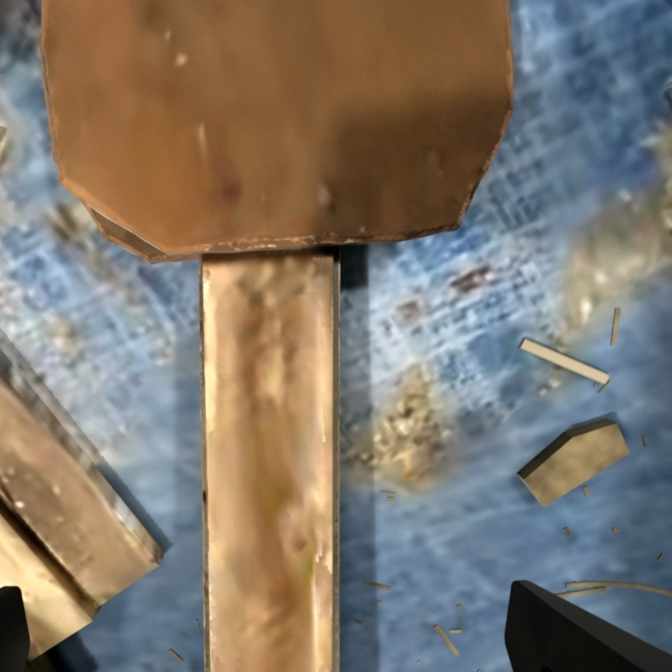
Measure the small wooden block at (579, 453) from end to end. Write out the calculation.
Real span ≈ 5.8 cm
Edges: (526, 487), (619, 428)
Span in the image = √((619 - 526)² + (487 - 428)²) = 110 px
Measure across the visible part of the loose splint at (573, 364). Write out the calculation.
Real span ≈ 5.2 cm
Edges: (520, 342), (607, 379)
Span in the image = √((607 - 520)² + (379 - 342)²) = 95 px
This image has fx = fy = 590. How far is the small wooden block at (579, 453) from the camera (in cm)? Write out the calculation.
Distance from the camera = focal length · real span / span in the image = 590 · 5.8 / 110 = 31.1 cm
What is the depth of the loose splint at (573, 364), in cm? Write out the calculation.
Distance from the camera = focal length · real span / span in the image = 590 · 5.2 / 95 = 32.3 cm
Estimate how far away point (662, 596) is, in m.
0.35
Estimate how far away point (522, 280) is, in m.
0.31
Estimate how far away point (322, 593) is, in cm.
26.6
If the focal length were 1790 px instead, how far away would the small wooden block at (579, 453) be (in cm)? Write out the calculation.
Distance from the camera = focal length · real span / span in the image = 1790 · 5.8 / 110 = 94.4 cm
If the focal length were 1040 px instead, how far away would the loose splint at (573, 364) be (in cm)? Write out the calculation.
Distance from the camera = focal length · real span / span in the image = 1040 · 5.2 / 95 = 56.9 cm
